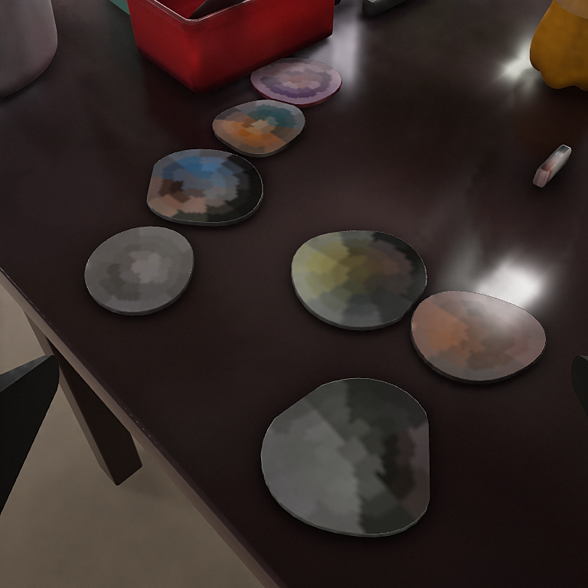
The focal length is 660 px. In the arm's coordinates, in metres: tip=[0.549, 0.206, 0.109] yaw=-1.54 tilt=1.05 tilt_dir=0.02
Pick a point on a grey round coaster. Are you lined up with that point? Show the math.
Grey round coaster: pixel (318, 450)
Where the gripper would land if lowered vertically: (299, 573)
Error right in the picture ~ 0.009 m
Error up in the picture ~ 0.053 m
Picture right, in the arm's axes = (cos(yaw), sin(yaw)) = (cos(-1.54), sin(-1.54)) = (0.031, -1.000)
Picture up, in the arm's axes = (-sin(yaw), cos(yaw)) = (1.000, 0.031)
Move = error right * picture right + error up * picture up = 0.009 * (0.031, -1.000) + 0.053 * (1.000, 0.031) = (0.053, -0.007) m
Target = tip + move = (0.549, 0.206) + (0.053, -0.007) = (0.602, 0.199) m
Distance to move = sqrt(0.053**2 + (-0.007)**2) = 0.053 m
Lined up (within 0.02 m)? 0.053 >= 0.02, so no
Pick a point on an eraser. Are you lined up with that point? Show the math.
Eraser: pixel (550, 165)
Where the gripper would land if lowered vertically: (299, 573)
Error right in the picture ~ 0.162 m
Error up in the picture ~ 0.245 m
Picture right, in the arm's axes = (cos(yaw), sin(yaw)) = (cos(-1.54), sin(-1.54)) = (0.031, -1.000)
Picture up, in the arm's axes = (-sin(yaw), cos(yaw)) = (1.000, 0.031)
Move = error right * picture right + error up * picture up = 0.162 * (0.031, -1.000) + 0.245 * (1.000, 0.031) = (0.250, -0.154) m
Target = tip + move = (0.549, 0.206) + (0.250, -0.154) = (0.799, 0.052) m
Distance to move = sqrt(0.250**2 + (-0.154)**2) = 0.294 m
Lined up (within 0.02 m)? 0.294 >= 0.02, so no
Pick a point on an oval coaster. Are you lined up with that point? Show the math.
Oval coaster: pixel (507, 341)
Where the gripper would land if lowered vertically: (299, 573)
Error right in the picture ~ 0.109 m
Error up in the picture ~ 0.115 m
Picture right, in the arm's axes = (cos(yaw), sin(yaw)) = (cos(-1.54), sin(-1.54)) = (0.031, -1.000)
Picture up, in the arm's axes = (-sin(yaw), cos(yaw)) = (1.000, 0.031)
Move = error right * picture right + error up * picture up = 0.109 * (0.031, -1.000) + 0.115 * (1.000, 0.031) = (0.118, -0.105) m
Target = tip + move = (0.549, 0.206) + (0.118, -0.105) = (0.667, 0.101) m
Distance to move = sqrt(0.118**2 + (-0.105)**2) = 0.158 m
Lined up (within 0.02 m)? 0.158 >= 0.02, so no
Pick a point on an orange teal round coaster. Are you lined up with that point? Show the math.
Orange teal round coaster: pixel (270, 121)
Where the gripper would land if lowered vertically: (299, 573)
Error right in the picture ~ -0.019 m
Error up in the picture ~ 0.303 m
Picture right, in the arm's axes = (cos(yaw), sin(yaw)) = (cos(-1.54), sin(-1.54)) = (0.031, -1.000)
Picture up, in the arm's axes = (-sin(yaw), cos(yaw)) = (1.000, 0.031)
Move = error right * picture right + error up * picture up = -0.019 * (0.031, -1.000) + 0.303 * (1.000, 0.031) = (0.302, 0.028) m
Target = tip + move = (0.549, 0.206) + (0.302, 0.028) = (0.851, 0.234) m
Distance to move = sqrt(0.302**2 + 0.028**2) = 0.303 m
Lined up (within 0.02 m)? 0.303 >= 0.02, so no
